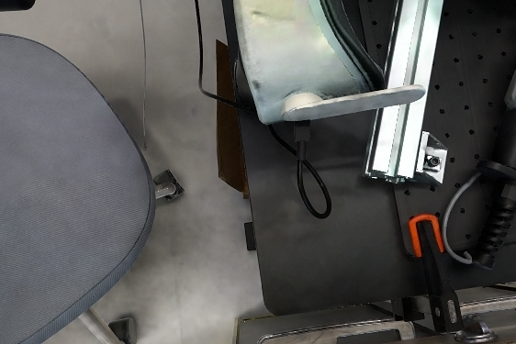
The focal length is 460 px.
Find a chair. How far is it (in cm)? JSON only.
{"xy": [5, 174], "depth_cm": 67.6}
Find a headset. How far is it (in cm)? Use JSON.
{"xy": [312, 45], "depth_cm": 30.8}
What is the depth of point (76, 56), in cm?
117.4
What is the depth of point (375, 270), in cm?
44.4
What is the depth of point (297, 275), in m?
0.441
